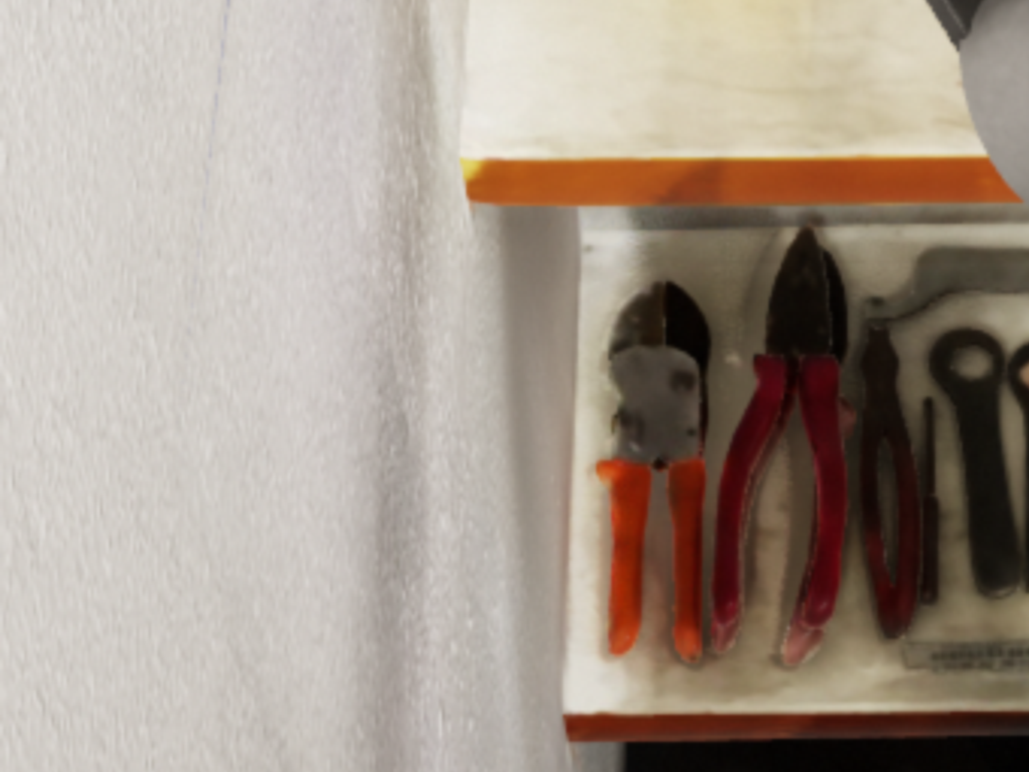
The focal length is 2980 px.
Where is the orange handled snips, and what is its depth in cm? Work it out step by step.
Pixel: (643, 422)
Edges: (596, 470), (704, 472)
Size in pixels = √((704 − 596)² + (472 − 470)²) = 108 px
Actual size ≈ 5.2 cm
Distance from the camera = focal length × actual size / size in pixels = 2980 × 5.2 / 108 = 143.5 cm
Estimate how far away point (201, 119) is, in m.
0.63
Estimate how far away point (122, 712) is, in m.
0.55
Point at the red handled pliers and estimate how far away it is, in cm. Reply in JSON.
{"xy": [797, 295], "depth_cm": 143.5}
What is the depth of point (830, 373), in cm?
140.7
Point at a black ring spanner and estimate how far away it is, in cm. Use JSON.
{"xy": [1003, 561], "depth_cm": 140.0}
